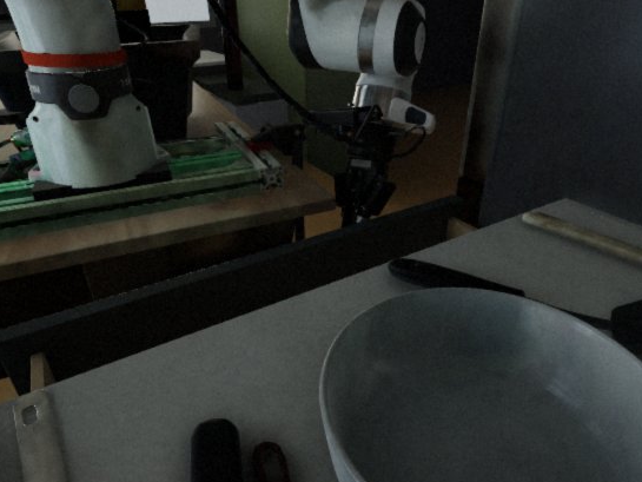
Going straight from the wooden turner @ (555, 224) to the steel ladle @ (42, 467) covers 52.2 centimeters.
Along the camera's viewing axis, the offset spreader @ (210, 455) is 25.2 centimeters out.
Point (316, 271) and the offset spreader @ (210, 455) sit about 38.4 centimeters from each other.
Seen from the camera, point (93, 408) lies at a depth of 30.3 centimeters.
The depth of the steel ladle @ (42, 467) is 26.3 centimeters.
